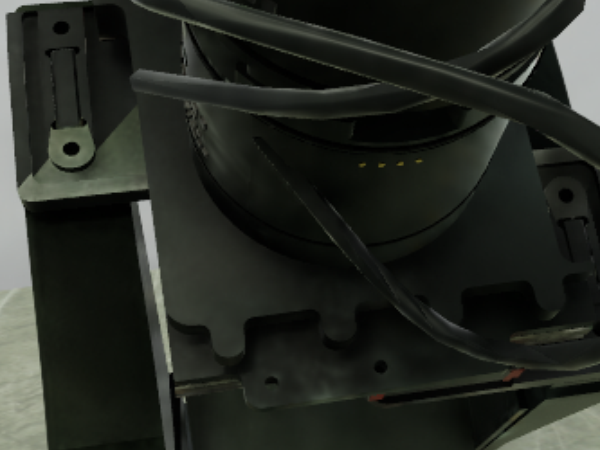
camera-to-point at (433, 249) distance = 20.3 cm
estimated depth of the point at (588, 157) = 9.9 cm
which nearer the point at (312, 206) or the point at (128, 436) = the point at (312, 206)
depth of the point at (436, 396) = 21.1 cm
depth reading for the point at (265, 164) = 17.1 cm
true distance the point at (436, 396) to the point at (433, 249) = 3.0 cm
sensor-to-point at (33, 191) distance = 22.0 cm
